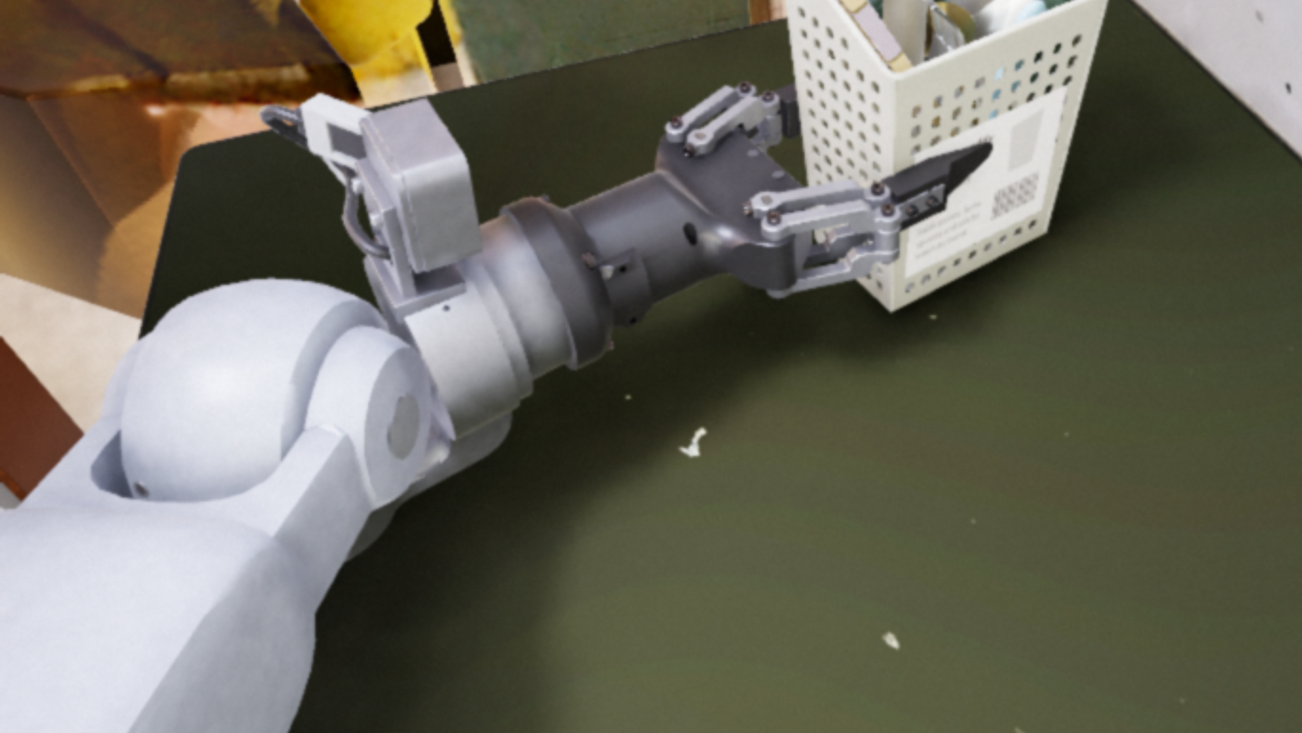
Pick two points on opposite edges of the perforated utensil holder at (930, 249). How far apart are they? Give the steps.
Real span ~ 12.6 cm
Edges: (799, 110), (1068, 153)
Span in the image = sqrt((1068 - 799)**2 + (153 - 110)**2) = 272 px
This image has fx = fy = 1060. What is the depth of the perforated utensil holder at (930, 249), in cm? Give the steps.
Distance = focal length * real span / span in the image = 1060 * 12.6 / 272 = 49.1 cm
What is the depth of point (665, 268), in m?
0.407
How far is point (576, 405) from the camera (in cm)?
47.7
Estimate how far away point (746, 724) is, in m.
0.366
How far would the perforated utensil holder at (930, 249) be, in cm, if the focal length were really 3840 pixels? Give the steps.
Distance = focal length * real span / span in the image = 3840 * 12.6 / 272 = 177.9 cm
